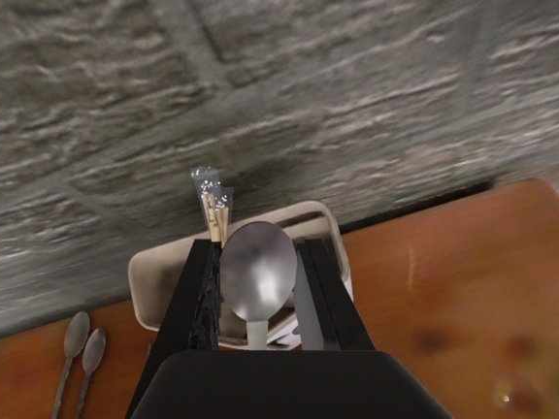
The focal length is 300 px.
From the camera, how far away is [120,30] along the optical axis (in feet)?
0.472

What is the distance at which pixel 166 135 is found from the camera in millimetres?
206

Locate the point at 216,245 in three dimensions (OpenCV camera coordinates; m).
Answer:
(-0.023, 0.013, 0.108)

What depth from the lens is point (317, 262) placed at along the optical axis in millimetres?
101

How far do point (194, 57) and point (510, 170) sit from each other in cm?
36.2

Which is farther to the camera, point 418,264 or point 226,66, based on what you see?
point 418,264

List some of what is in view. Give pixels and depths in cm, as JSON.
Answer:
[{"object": "long steel spoon", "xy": [92, 358], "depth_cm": 37.9}, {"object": "silver metal spoon", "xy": [259, 258], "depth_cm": 11.8}]

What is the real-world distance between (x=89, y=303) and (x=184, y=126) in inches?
15.44

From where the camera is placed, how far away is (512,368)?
0.280 meters

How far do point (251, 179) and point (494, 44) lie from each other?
7.52 inches

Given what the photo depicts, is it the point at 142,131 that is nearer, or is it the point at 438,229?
the point at 142,131

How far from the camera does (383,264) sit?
0.345m

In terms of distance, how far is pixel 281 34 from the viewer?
167mm

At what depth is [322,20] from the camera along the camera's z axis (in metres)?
0.166

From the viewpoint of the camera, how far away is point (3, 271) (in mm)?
311

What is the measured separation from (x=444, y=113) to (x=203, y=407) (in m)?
0.285

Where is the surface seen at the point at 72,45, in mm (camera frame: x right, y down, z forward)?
(-105, -83, 143)

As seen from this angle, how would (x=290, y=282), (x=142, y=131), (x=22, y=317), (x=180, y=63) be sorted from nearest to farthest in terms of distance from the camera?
(x=290, y=282)
(x=180, y=63)
(x=142, y=131)
(x=22, y=317)
